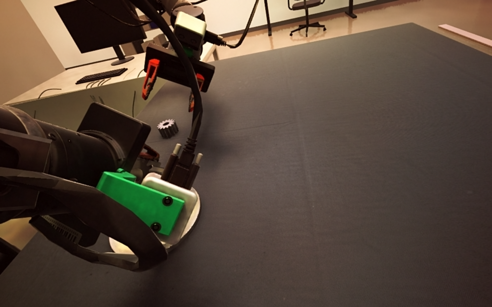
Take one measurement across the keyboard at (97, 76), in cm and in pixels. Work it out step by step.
Actual size: about 36.9 cm
Opposite edges: (76, 81), (126, 70)
Apparent size = sqrt((126 - 76)^2 + (81 - 70)^2) = 51 px
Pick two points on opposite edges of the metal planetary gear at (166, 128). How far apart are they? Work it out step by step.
Actual size: about 4.1 cm
Opposite edges: (159, 132), (176, 124)
Apparent size = sqrt((176 - 159)^2 + (132 - 124)^2) = 19 px
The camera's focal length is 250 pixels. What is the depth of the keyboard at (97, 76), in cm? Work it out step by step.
Depth = focal length * actual size / apparent size = 250 * 36.9 / 51 = 180.9 cm
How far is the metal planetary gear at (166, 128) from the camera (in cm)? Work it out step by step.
Depth = focal length * actual size / apparent size = 250 * 4.1 / 19 = 53.9 cm
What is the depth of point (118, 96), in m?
1.402
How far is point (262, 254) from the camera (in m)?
0.292
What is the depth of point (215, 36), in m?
0.372
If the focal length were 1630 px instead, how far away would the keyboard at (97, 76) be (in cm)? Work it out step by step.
Depth = focal length * actual size / apparent size = 1630 * 36.9 / 51 = 1179.4 cm
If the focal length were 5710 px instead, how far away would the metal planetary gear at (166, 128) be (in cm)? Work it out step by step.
Depth = focal length * actual size / apparent size = 5710 * 4.1 / 19 = 1232.2 cm
